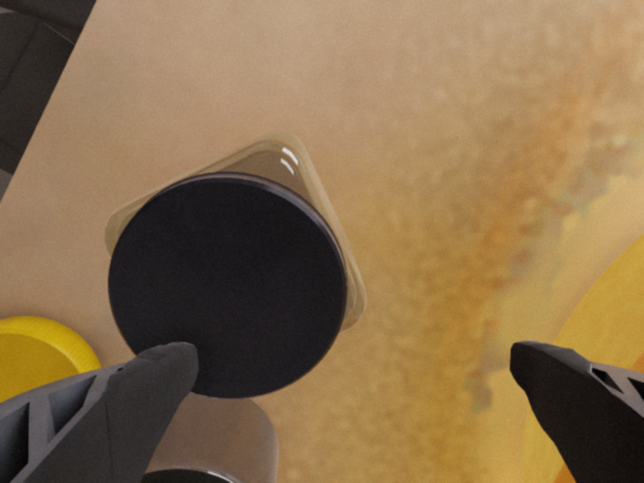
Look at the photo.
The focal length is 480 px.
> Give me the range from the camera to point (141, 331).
0.147 meters
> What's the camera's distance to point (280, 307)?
0.147 meters
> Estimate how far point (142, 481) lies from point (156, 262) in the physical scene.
0.106 meters
